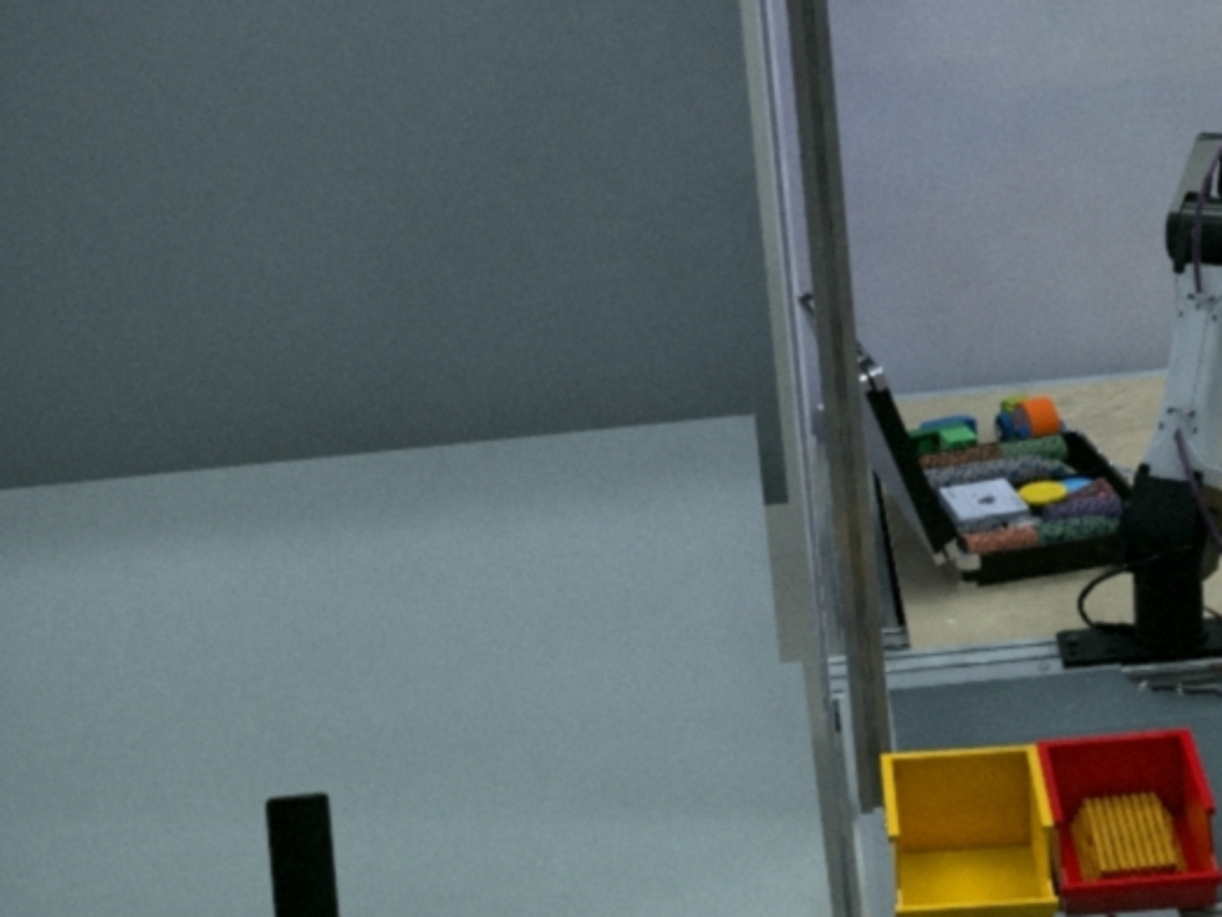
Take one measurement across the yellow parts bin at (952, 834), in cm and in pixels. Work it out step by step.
Physical span ≈ 11.8 cm
Edges: (891, 848), (1049, 838)
Span in the image = √((1049 − 891)² + (848 − 838)²) = 158 px
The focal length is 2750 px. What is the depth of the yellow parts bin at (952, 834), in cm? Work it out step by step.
Depth = focal length × physical span ÷ span in the image = 2750 × 11.8 ÷ 158 = 205.4 cm
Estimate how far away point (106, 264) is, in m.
3.147
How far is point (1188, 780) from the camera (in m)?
2.124
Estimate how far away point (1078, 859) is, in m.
2.104
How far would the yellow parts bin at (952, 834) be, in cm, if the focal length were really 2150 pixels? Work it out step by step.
Depth = focal length × physical span ÷ span in the image = 2150 × 11.8 ÷ 158 = 160.6 cm
